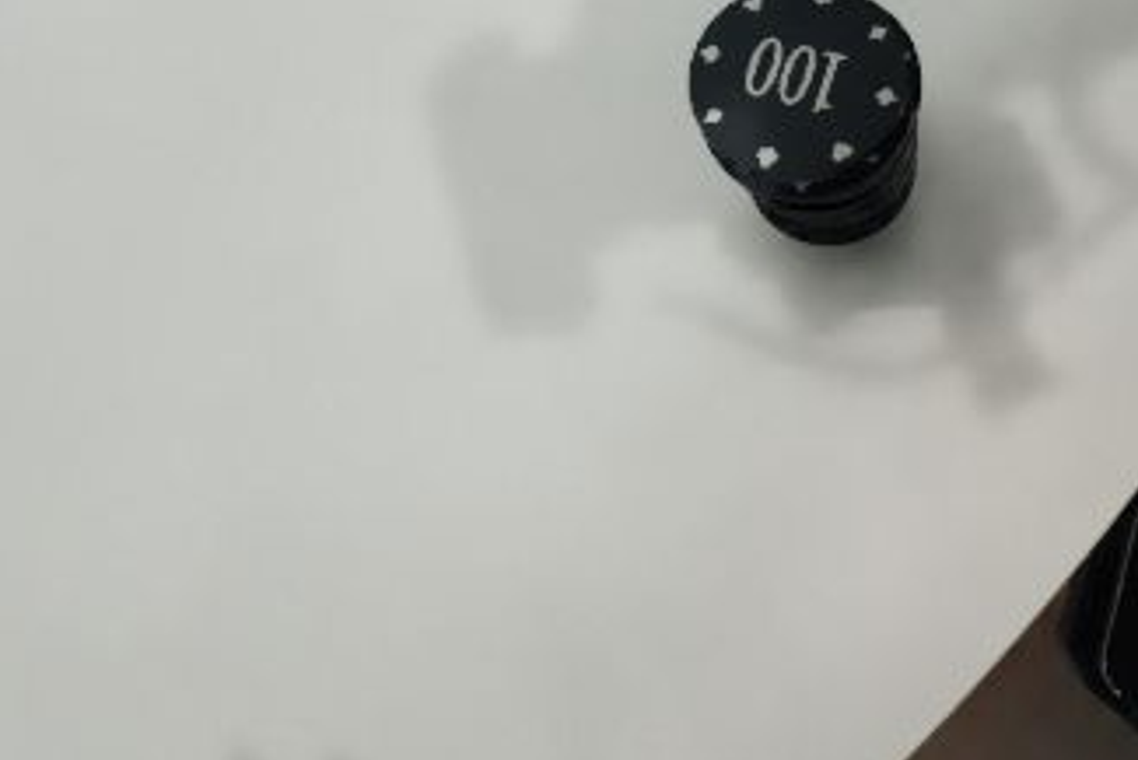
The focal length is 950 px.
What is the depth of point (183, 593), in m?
0.24
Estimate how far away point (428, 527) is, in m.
0.22
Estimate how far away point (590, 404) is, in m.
0.21
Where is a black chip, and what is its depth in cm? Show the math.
Pixel: (768, 54)
Endpoints: (689, 82), (906, 82)
Size in pixels = 906 - 689 = 217 px
True size ≈ 3.8 cm
Depth = focal length × true size / size in pixels = 950 × 3.8 / 217 = 16.6 cm
